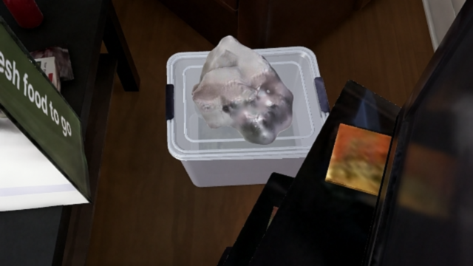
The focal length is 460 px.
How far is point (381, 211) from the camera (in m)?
0.735
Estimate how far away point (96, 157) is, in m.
1.309
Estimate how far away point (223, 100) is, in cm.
116.6
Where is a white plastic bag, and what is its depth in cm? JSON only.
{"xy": [241, 79], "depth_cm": 119.6}
